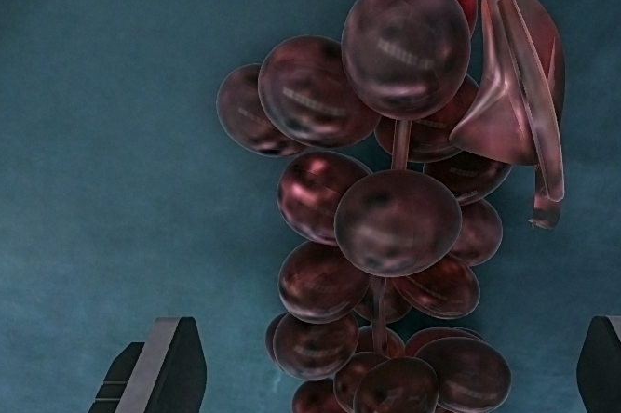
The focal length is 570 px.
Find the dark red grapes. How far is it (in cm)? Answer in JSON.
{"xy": [305, 102], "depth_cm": 8.4}
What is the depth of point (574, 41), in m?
0.122
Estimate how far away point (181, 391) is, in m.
0.114
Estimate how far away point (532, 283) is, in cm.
16.1
